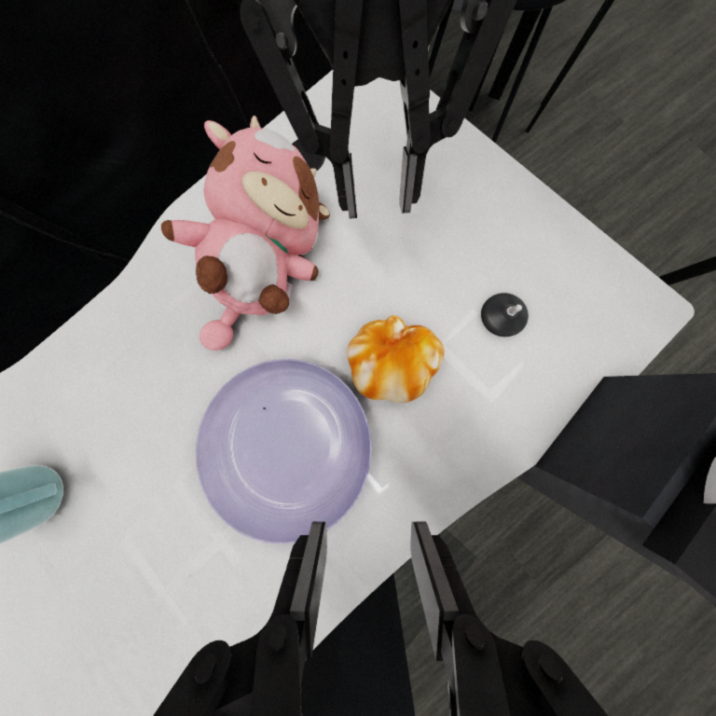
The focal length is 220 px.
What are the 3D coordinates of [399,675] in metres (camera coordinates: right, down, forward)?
(0.064, 0.487, 0.342)

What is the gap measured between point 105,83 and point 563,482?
92.5 centimetres

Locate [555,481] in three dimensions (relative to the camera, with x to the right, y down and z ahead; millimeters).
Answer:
(224, 140, 253)

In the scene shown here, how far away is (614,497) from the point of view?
0.596 ft

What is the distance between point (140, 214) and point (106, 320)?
0.47 meters

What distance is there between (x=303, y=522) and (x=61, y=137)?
2.561 feet

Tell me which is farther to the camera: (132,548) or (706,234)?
(706,234)

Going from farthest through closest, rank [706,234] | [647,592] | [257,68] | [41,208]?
[706,234]
[647,592]
[257,68]
[41,208]

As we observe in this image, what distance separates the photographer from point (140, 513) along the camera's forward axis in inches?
10.68

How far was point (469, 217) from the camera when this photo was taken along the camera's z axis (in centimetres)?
30.1

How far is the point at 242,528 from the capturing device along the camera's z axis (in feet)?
0.79

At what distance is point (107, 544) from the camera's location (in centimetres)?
26.8

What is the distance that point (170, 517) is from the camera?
27.0 cm

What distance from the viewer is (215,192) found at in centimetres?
21.0

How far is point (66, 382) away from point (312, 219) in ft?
1.26

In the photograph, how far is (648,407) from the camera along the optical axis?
8.18 inches

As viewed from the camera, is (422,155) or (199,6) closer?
(422,155)
